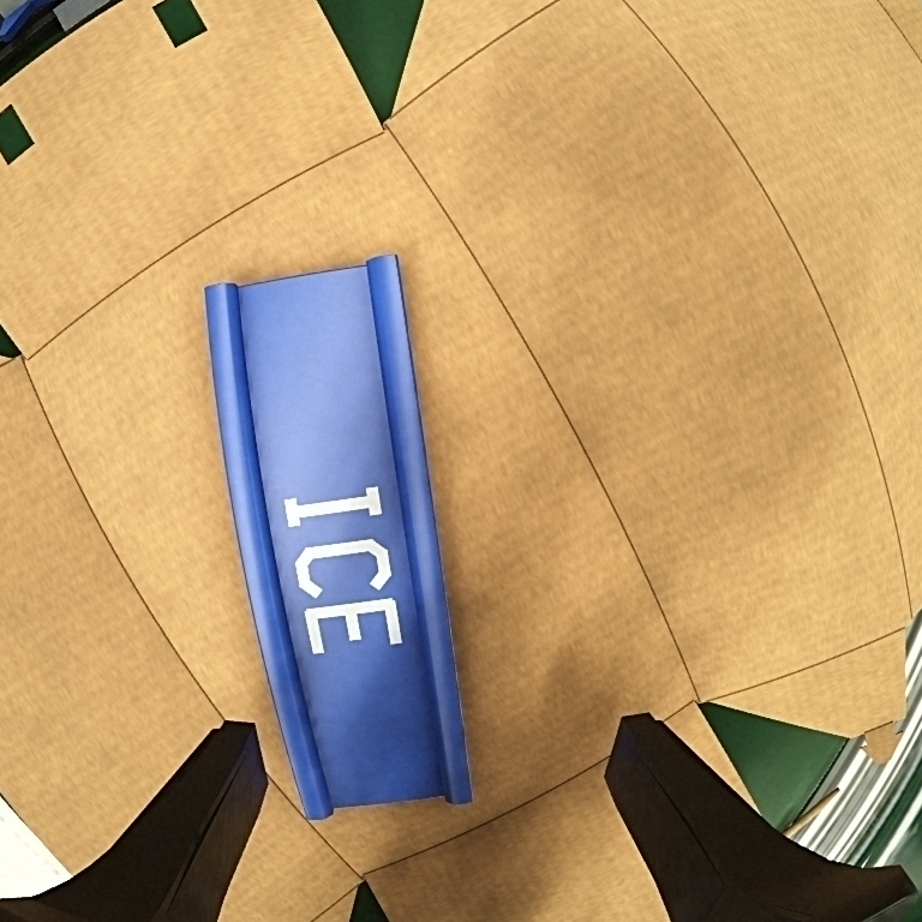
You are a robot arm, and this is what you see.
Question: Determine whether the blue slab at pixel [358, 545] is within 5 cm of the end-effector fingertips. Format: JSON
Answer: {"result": false}

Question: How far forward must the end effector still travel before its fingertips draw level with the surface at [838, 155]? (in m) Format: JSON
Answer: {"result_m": 0.055}

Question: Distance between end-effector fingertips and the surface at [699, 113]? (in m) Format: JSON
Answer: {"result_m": 0.189}

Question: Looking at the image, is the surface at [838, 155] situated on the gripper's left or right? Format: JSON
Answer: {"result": "right"}

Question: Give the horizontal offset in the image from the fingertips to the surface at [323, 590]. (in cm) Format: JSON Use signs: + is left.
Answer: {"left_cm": 3.4}

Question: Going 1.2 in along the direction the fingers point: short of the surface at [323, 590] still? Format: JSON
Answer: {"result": true}

